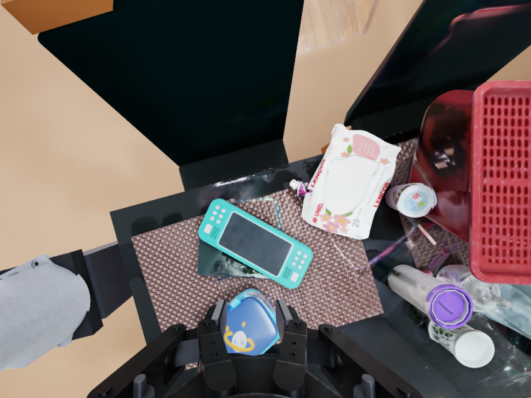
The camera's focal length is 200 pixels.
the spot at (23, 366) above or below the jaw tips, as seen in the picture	Below
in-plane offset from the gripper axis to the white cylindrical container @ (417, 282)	28.5 cm to the right, then 3.0 cm down
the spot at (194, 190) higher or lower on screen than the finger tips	Higher
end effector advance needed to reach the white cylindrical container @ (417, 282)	17.3 cm
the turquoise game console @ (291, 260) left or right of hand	Right
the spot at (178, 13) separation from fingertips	42.5 cm
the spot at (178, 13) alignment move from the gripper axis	11.1 cm to the left, then 39.6 cm up
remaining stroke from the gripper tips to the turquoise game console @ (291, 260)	21.1 cm
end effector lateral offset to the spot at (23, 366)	36.6 cm to the left
